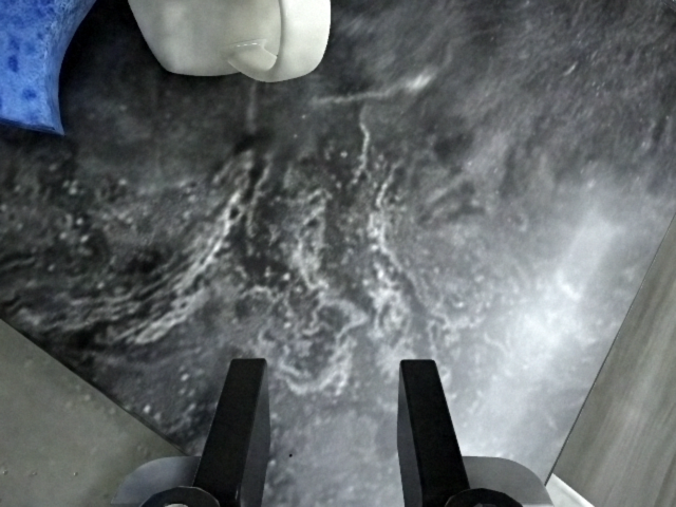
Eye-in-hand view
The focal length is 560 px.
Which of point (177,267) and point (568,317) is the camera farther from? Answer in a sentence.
Between point (177,267) and point (568,317), the one lying at greater depth is point (568,317).
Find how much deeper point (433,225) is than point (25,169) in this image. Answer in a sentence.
The depth of point (433,225) exceeds that of point (25,169) by 1.6 in.
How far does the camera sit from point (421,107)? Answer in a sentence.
The distance between the camera and point (421,107) comes out to 11.0 in.
